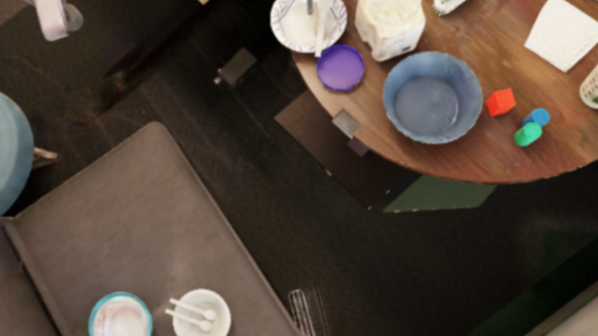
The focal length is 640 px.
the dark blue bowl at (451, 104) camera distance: 1.25 meters.
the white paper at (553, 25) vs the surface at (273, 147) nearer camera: The white paper at (553, 25).
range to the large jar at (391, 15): 1.17 meters.
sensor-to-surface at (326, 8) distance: 1.26 meters.
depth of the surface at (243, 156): 2.35 meters.
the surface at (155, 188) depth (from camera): 1.94 meters.
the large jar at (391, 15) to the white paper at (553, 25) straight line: 0.33 meters.
